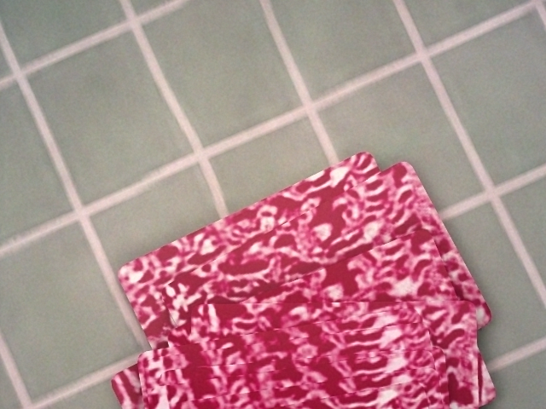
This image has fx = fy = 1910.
camera to the pink cards located at <241, 258> distance pls
Measure in mm.

582 mm

Is pixel <158, 185> nearer than 300 mm to the camera or not? Reply YES or NO.

NO

Estimate the camera's range to pixel <320, 197>. Measure in mm.

586 mm

Camera distance of pixel <173, 106>? Measure in mm.

591 mm

Tell me how far into the scene pixel <63, 290> sits, measured from the camera. Measure in mm.

585 mm

How far away does pixel <26, 111> sit from the point where this was shot? Measure in mm.

591 mm

